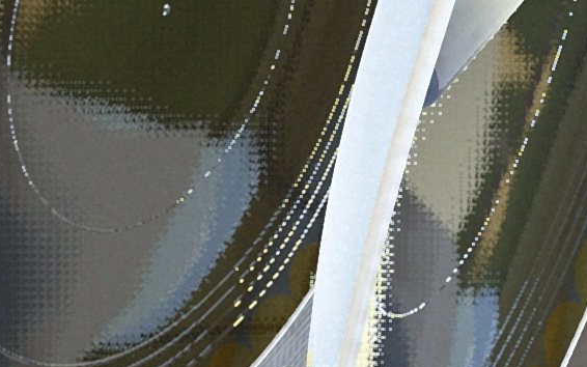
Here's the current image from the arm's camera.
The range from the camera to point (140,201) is 0.247 metres.
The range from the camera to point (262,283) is 0.292 metres.
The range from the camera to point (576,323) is 0.264 metres.
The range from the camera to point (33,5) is 0.190 metres.
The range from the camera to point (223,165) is 0.274 metres.
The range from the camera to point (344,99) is 0.304 metres.
